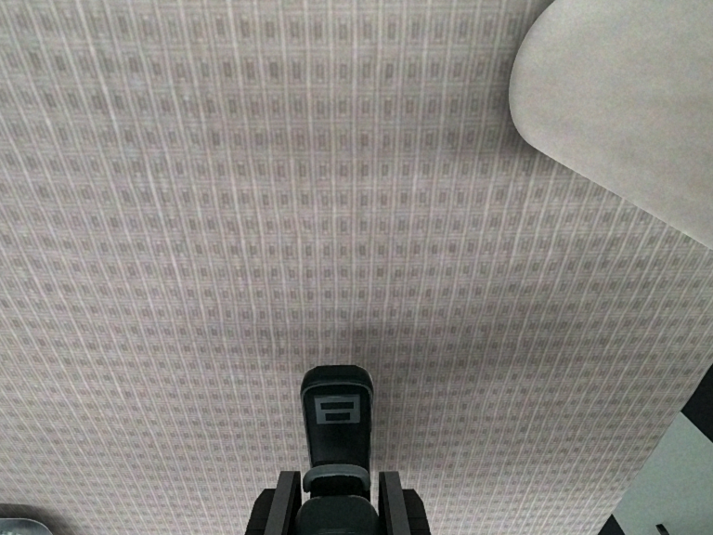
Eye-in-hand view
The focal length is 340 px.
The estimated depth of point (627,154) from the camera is 67 mm.
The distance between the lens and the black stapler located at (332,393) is 136 mm.
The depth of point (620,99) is 65 mm.
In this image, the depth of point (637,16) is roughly 63 mm.
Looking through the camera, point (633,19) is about 64 mm away.
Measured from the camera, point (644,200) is 71 mm away.
